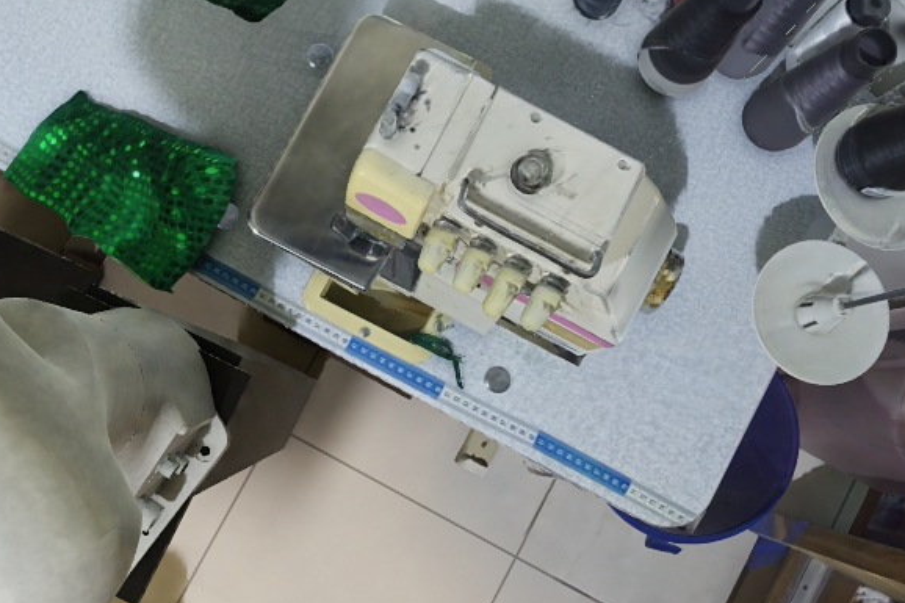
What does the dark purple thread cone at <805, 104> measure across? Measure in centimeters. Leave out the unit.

5.3

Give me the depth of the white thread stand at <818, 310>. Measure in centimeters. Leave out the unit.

68.2

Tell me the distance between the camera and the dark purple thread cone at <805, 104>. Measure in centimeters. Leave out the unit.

73.2

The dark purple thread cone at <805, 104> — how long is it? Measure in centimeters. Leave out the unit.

16.3

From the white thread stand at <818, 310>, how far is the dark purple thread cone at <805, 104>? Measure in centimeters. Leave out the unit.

19.1

